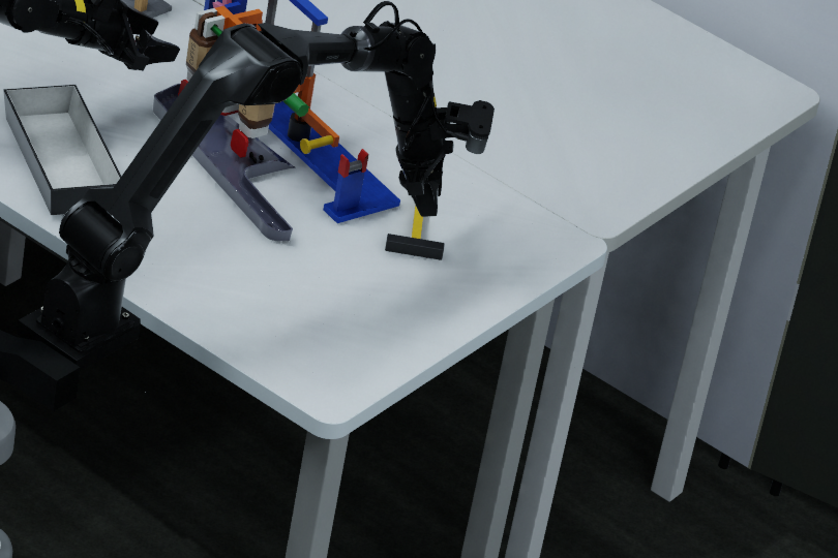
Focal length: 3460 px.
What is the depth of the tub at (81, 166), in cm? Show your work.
True size: about 10.5 cm
Opposite edges: (23, 156), (94, 123)
Size in pixels = sqrt((94 - 23)^2 + (156 - 123)^2) = 78 px
Distance from the camera = focal length * true size / size in pixels = 3460 * 10.5 / 78 = 465.8 cm
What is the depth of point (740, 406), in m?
5.425
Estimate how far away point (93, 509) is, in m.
5.155
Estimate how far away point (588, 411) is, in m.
5.563
